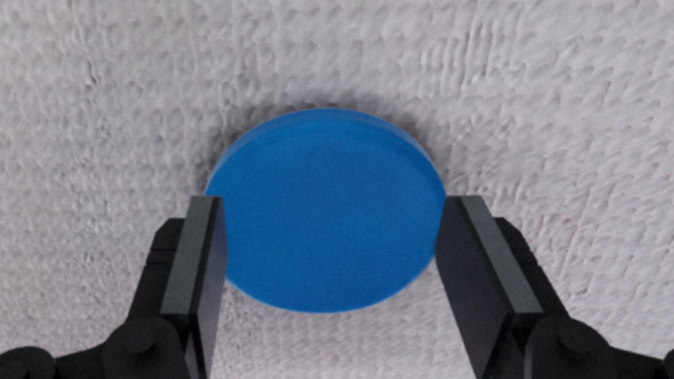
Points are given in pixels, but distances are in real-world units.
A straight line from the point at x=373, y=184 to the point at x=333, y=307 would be 7 cm long.
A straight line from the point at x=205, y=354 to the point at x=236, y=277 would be 13 cm long.
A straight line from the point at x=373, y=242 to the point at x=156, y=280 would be 13 cm long.
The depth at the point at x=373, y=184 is 20 cm.
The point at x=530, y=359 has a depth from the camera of 8 cm.
